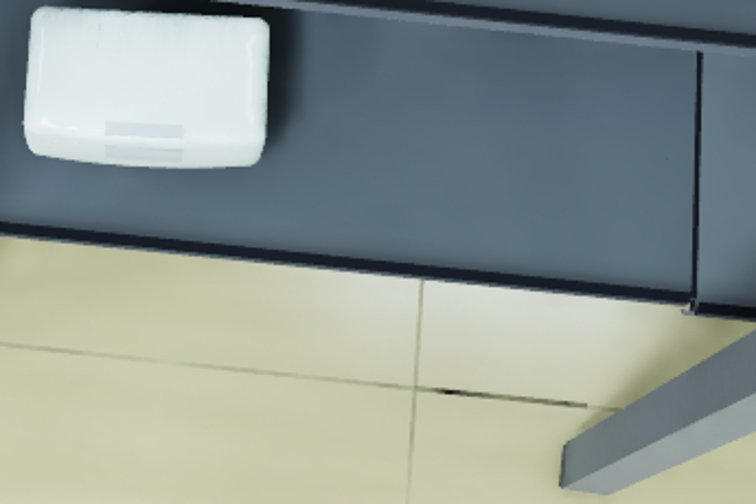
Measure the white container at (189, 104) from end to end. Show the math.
True size ~ 19.5 cm
Opposite edges: (26, 82), (266, 95)
Size in the image = sqrt((266 - 26)**2 + (95 - 82)**2) = 240 px
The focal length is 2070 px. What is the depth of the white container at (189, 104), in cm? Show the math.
Depth = focal length * true size / size in the image = 2070 * 19.5 / 240 = 168.2 cm
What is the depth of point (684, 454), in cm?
157.2
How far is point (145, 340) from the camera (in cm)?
190.1
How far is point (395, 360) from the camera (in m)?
1.906
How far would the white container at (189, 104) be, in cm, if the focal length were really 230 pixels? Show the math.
Depth = focal length * true size / size in the image = 230 * 19.5 / 240 = 18.7 cm
